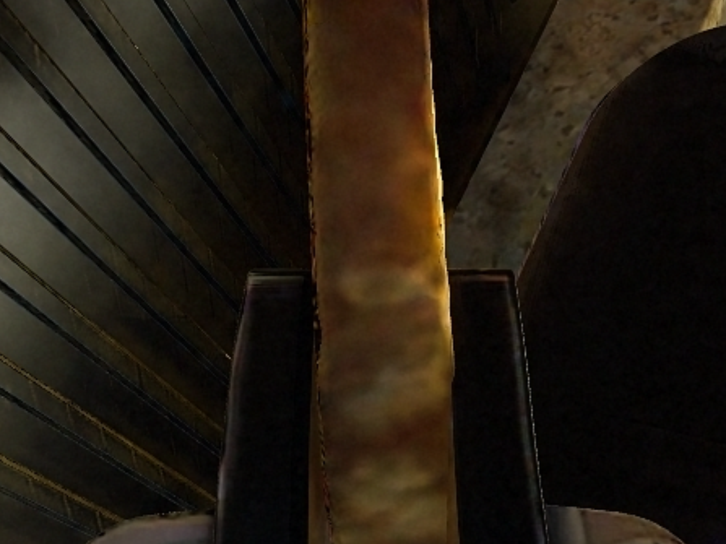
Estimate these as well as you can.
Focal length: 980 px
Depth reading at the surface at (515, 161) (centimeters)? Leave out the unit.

47.0

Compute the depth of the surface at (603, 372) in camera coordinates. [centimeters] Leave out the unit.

30.6

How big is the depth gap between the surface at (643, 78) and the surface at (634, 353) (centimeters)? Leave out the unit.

7.7

